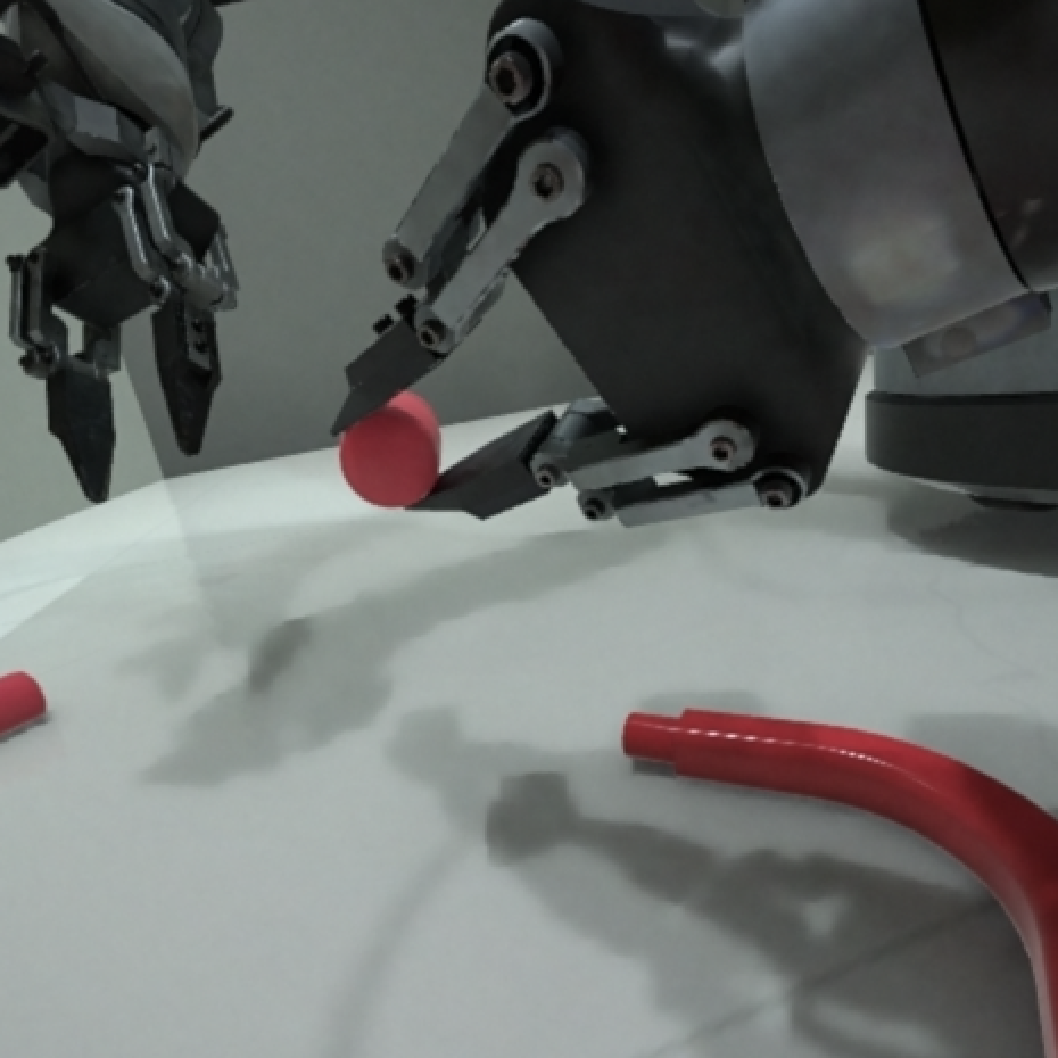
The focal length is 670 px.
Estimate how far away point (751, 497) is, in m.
0.128
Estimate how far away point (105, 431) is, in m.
0.292
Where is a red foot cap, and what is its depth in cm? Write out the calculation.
Pixel: (397, 433)
Edges: (348, 486), (439, 427)
Span in the image = √((439 - 348)² + (486 - 427)²) = 108 px
Physical span ≈ 3.1 cm
Depth = focal length · physical span / span in the image = 670 · 3.1 / 108 = 19.2 cm
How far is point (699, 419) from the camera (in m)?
0.128
